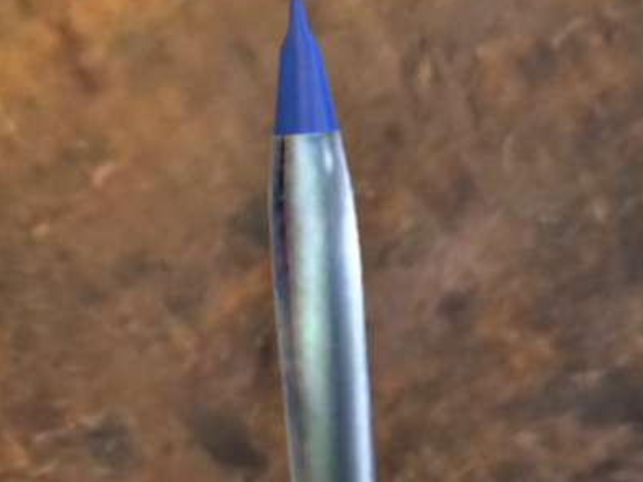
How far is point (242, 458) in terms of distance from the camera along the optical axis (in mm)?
135

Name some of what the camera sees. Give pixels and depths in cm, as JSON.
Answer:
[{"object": "silver pen", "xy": [313, 311], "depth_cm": 7.6}]

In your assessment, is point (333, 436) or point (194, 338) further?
point (194, 338)

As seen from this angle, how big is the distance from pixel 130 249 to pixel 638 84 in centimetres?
8.7

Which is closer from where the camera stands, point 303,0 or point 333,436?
point 333,436

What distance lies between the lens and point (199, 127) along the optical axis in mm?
124

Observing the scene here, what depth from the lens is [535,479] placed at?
0.462ft

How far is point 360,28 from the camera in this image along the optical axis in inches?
4.85

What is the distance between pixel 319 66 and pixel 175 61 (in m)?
0.053

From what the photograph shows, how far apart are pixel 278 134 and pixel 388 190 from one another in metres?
0.055

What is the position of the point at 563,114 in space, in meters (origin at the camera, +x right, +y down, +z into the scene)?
(0.039, -0.021, 0.128)

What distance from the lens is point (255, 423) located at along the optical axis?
13.4cm

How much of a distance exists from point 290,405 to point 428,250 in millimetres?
58

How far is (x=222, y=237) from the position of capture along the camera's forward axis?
128 millimetres

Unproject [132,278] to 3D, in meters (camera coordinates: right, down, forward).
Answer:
(-0.031, 0.006, 0.128)

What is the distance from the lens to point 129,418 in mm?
132

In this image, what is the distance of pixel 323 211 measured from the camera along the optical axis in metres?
0.075
